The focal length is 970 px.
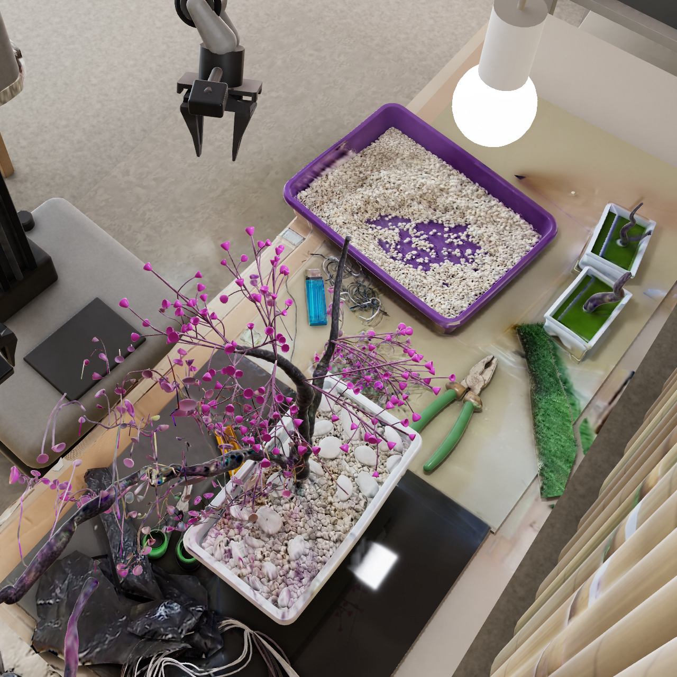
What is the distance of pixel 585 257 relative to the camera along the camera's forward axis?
1315 millimetres

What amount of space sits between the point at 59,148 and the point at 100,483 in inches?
60.10

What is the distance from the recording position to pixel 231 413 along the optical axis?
957 millimetres

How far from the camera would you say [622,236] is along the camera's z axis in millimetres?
1305

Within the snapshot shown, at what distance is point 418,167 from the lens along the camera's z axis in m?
1.412

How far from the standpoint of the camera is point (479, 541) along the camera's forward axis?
1.150 m

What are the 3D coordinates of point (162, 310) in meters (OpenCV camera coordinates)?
(-0.163, -0.026, 0.897)

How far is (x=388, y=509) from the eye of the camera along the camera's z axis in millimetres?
1164

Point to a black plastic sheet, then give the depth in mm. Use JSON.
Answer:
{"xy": [190, 583], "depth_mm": 1100}

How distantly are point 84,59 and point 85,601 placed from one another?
6.934ft

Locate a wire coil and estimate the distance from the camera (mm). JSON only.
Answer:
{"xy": [292, 672], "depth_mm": 1059}

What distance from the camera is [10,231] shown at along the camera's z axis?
1.848 metres

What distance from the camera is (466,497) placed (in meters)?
1.178

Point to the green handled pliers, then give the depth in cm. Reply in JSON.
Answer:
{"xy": [474, 376], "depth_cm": 124.2}

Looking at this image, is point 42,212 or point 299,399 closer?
point 299,399

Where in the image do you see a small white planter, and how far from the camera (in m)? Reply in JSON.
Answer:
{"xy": [585, 310], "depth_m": 1.267}

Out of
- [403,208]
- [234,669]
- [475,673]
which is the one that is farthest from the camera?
[475,673]

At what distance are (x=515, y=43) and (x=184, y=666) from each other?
2.408 ft

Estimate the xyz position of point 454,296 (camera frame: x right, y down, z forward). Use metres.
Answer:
(0.155, -0.055, 1.294)

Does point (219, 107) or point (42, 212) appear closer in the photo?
point (219, 107)

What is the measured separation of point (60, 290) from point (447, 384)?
109.2 centimetres

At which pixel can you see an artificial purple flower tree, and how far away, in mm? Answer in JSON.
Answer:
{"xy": [227, 461], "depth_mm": 918}

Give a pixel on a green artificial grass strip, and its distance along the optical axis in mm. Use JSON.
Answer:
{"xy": [550, 431], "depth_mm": 1223}
